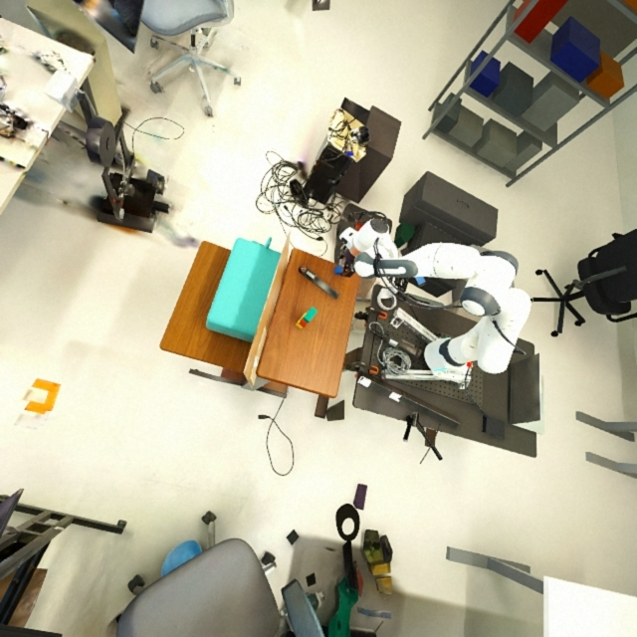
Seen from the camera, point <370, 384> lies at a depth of 1.49 m.
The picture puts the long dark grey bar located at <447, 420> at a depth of 1.56 m.
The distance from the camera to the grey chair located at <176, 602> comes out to 1.21 m.
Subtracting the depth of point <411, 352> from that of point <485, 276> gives -0.56 m.
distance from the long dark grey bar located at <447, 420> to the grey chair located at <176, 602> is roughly 1.25 m
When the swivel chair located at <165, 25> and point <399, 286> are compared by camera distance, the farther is the swivel chair located at <165, 25>.
